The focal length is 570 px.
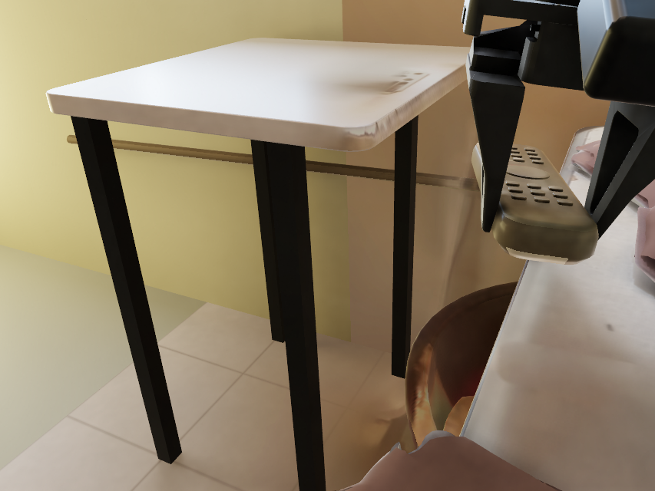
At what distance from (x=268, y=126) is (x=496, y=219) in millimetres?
474

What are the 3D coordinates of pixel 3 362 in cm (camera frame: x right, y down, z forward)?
(-87.8, 31.8, 156.7)

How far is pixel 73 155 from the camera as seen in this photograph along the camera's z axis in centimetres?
177.6

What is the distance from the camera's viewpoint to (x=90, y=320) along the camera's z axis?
172.8 centimetres

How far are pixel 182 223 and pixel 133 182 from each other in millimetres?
192

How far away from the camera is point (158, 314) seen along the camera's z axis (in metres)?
1.741

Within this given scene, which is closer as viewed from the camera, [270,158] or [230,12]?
[270,158]

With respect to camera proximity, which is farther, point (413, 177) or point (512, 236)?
point (413, 177)

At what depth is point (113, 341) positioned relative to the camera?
163.1cm

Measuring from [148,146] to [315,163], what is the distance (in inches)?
20.45

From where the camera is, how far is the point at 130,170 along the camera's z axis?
5.537ft

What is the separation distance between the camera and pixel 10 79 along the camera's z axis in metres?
1.757

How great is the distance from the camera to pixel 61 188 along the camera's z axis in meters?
1.876

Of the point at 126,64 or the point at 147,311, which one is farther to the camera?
the point at 126,64

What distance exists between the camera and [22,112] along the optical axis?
5.901 ft

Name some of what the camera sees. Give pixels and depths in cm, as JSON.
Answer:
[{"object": "remote control", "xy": [540, 214], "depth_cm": 24.5}]

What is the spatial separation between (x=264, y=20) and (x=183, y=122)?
63.0 centimetres

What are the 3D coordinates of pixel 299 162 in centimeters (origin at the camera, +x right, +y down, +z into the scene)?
(-3.6, -11.1, 75.6)
